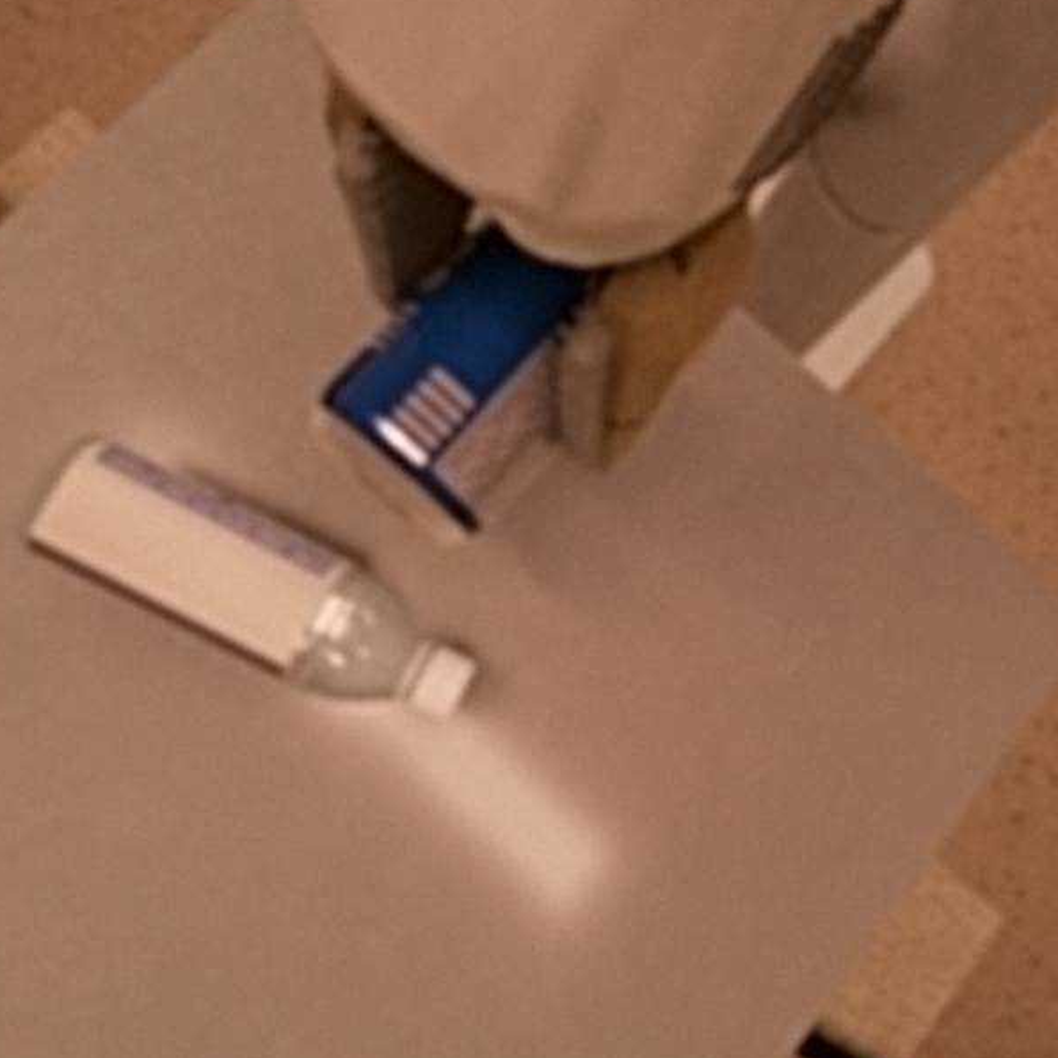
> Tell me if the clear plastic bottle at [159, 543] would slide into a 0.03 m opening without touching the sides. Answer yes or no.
No.
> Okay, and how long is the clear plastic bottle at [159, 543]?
0.176 m.
